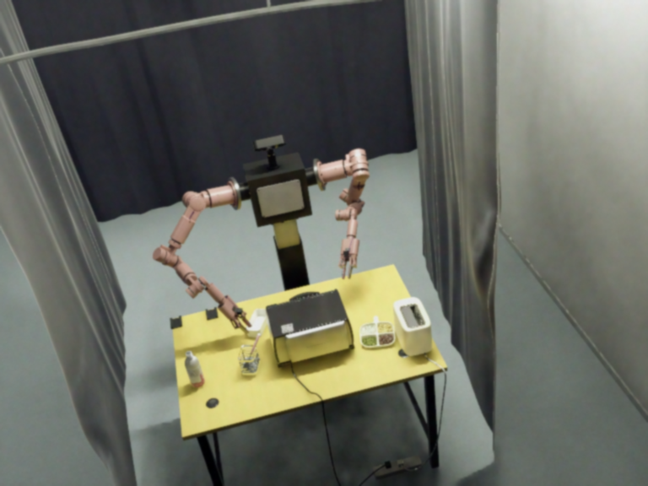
Prompt: From the camera, how far is point x=429, y=343? (in metres)
Response: 3.31 meters

Prompt: point x=300, y=445 further than 7.8 meters from cam
Response: no

Prompt: Can you tell how far the white divided snack tray at x=378, y=334 is from the camera? (in metres)
Response: 3.46 meters

Prompt: I want to know how far the cream toaster at x=419, y=340 is from the camera. (in metres)
Response: 3.28 meters

